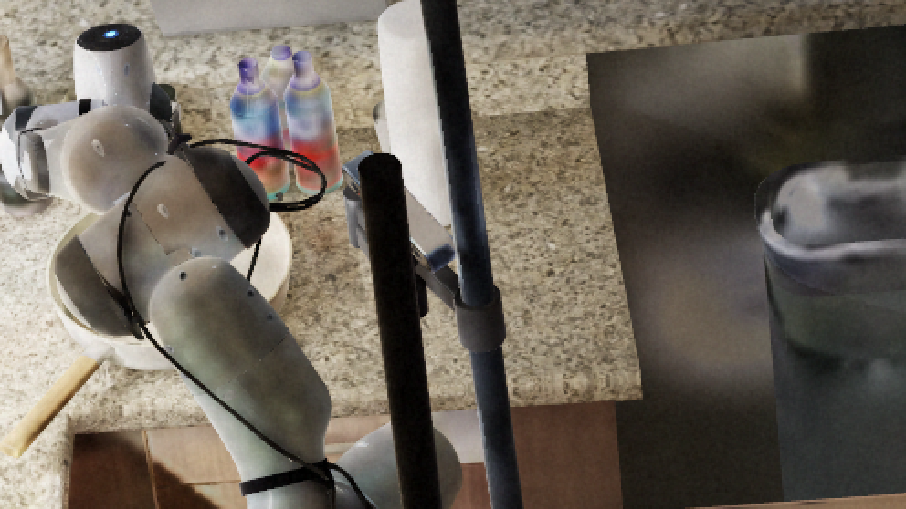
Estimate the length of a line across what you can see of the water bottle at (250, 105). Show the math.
Real size ≈ 5.6 cm
Edge pixels: (230, 109), (277, 101)
Size in pixels = √((277 - 230)² + (109 - 101)²) = 48 px
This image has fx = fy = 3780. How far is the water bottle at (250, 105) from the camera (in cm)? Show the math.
Distance = focal length × real size / size in pixels = 3780 × 5.6 / 48 = 441.0 cm
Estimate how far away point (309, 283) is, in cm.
441.1
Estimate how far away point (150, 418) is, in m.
4.285
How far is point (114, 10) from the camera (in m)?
4.662
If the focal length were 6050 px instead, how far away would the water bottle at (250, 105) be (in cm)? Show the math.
Distance = focal length × real size / size in pixels = 6050 × 5.6 / 48 = 705.8 cm
